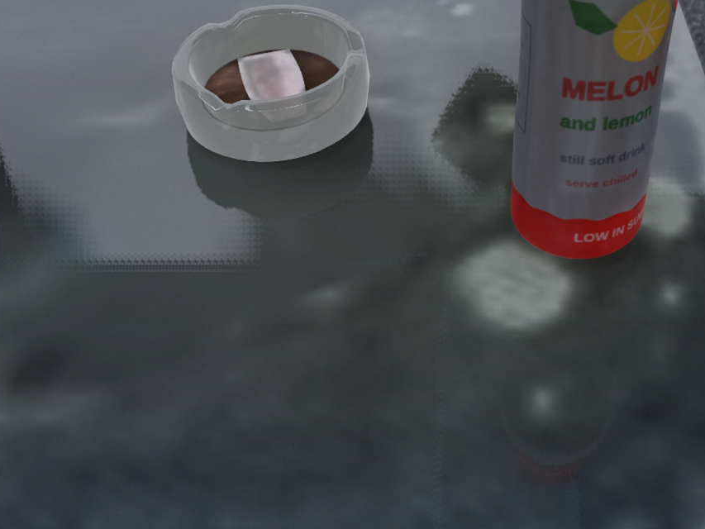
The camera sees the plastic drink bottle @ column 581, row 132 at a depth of 42.2 cm.
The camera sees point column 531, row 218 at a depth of 46.7 cm.
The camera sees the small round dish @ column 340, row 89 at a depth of 53.3 cm.
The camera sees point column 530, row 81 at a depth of 42.5 cm.
